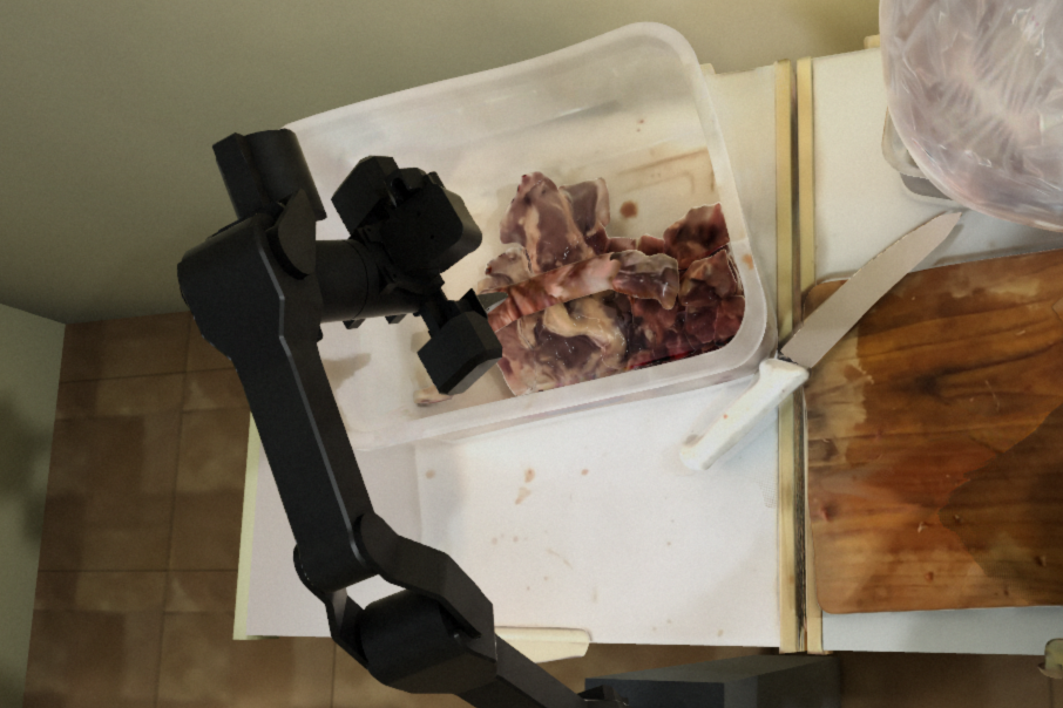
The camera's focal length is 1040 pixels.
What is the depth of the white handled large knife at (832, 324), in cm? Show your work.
Real span ≈ 33.2 cm
Edge pixels: (686, 467), (947, 214)
Apparent span = √((947 − 686)² + (467 − 214)²) = 363 px
Distance from the camera = focal length × real span / apparent span = 1040 × 33.2 / 363 = 95.1 cm
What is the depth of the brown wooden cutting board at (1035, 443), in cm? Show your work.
Real span ≈ 30.6 cm
Edge pixels: (1027, 253), (1042, 607)
Apparent span = √((1042 − 1027)² + (607 − 253)²) = 354 px
Distance from the camera = focal length × real span / apparent span = 1040 × 30.6 / 354 = 89.9 cm
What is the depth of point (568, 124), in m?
1.053
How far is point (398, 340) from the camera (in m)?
1.138
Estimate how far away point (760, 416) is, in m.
0.964
